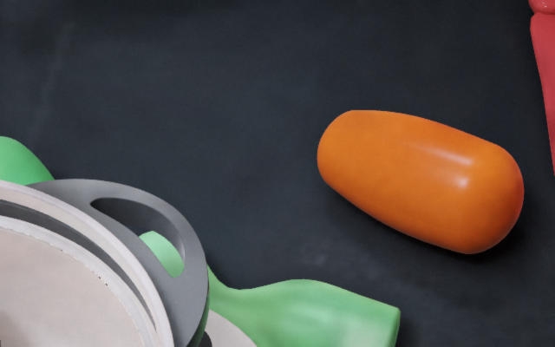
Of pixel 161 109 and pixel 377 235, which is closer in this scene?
pixel 377 235

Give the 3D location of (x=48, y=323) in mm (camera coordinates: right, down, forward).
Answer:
(-53, 35, 366)

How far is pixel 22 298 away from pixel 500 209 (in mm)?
133

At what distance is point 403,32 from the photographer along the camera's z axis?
1.661 feet

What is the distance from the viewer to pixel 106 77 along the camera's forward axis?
49.5cm

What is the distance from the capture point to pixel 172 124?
0.480 meters

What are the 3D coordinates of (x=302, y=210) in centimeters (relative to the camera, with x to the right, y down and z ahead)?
(0.7, 1.1, 45.4)

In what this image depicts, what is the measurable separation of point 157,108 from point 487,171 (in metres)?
0.117

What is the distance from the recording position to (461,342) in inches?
16.53

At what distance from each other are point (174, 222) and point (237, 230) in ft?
0.369

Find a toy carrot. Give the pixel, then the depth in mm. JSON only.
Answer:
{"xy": [381, 161], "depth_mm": 427}

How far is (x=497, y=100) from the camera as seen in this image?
48.4cm

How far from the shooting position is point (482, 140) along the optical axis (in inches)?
16.77

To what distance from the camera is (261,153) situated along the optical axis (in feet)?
1.543

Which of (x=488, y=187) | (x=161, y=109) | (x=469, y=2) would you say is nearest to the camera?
(x=488, y=187)

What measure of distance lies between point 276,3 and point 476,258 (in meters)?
0.125

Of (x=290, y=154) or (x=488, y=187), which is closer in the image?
(x=488, y=187)

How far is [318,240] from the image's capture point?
446 mm
